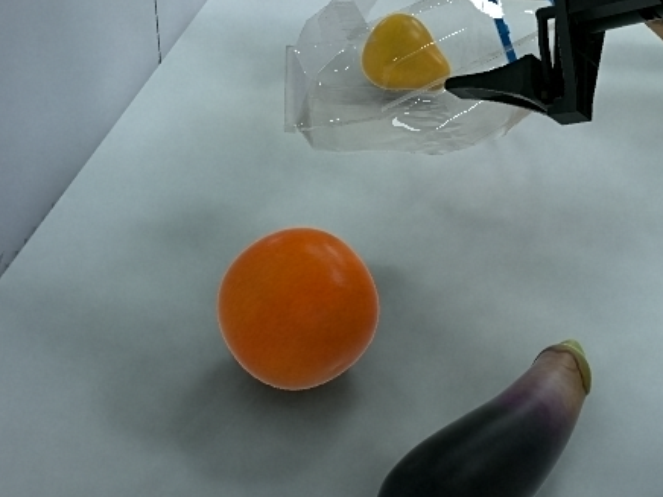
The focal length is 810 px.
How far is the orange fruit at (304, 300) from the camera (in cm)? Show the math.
True size ~ 7.5 cm
Edge pixels: (241, 364), (354, 251)
Apparent size = sqrt((354 - 241)**2 + (364 - 251)**2) = 160 px
Distance = focal length * true size / apparent size = 810 * 7.5 / 160 = 38.0 cm
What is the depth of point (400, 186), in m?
0.622
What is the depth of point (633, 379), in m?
0.437
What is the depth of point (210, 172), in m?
0.619
